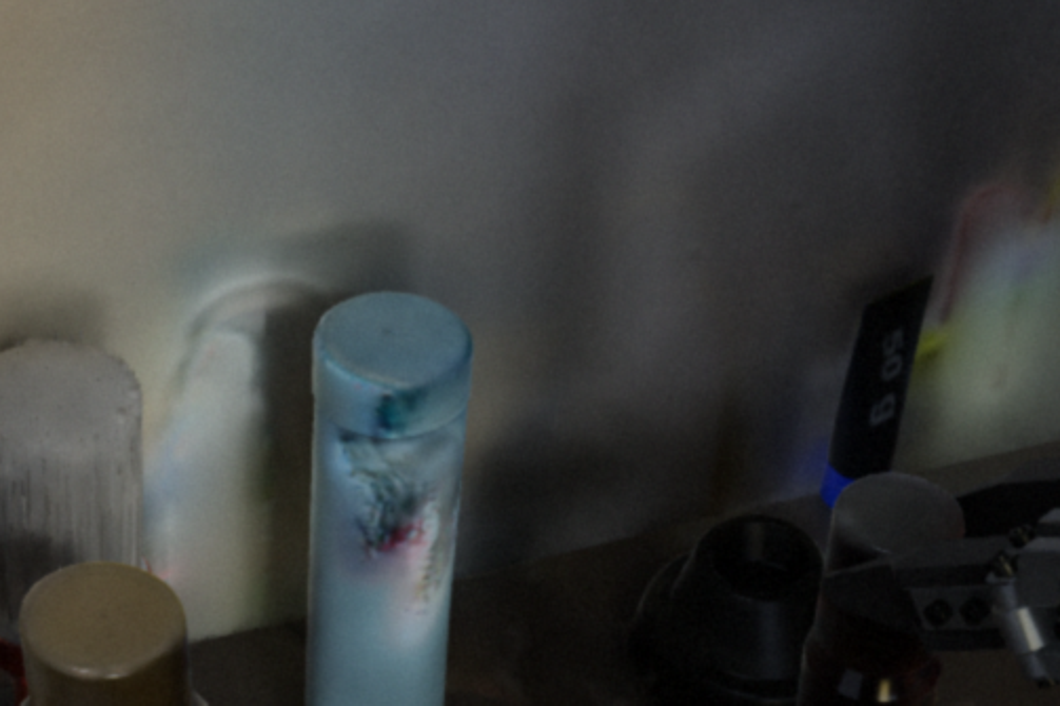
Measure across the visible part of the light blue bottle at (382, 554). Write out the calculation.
True span ~ 4.1 cm
Endpoints: (309, 552), (454, 557)
Span in the image = sqrt((454 - 309)**2 + (557 - 552)**2) = 145 px
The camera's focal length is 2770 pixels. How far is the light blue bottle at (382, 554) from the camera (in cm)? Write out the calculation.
Depth = focal length * true span / span in the image = 2770 * 4.1 / 145 = 78.3 cm
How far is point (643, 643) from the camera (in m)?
0.879
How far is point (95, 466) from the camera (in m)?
0.732
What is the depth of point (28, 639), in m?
0.636
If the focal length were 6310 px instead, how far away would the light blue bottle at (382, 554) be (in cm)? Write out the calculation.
Depth = focal length * true span / span in the image = 6310 * 4.1 / 145 = 178.4 cm
